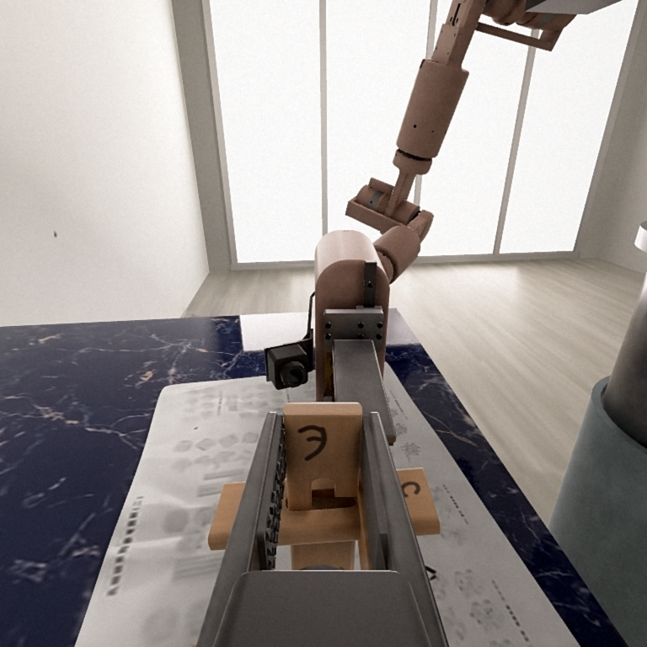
* **true distance the spot at pixel (324,375) to the light wooden notched block at (307,434):** 13.1cm.
* **true distance the spot at pixel (181,393) to the spot at pixel (569,410):** 171.7cm.
* **true distance the spot at pixel (2,640) to the spot at pixel (465,536):** 30.2cm.
* **true distance the spot at pixel (198,545) to the spot at pixel (453,449):** 23.7cm.
* **the light wooden notched block at (307,434) distance from viewpoint:** 14.0cm.
* **the spot at pixel (198,545) range from camera:** 27.5cm.
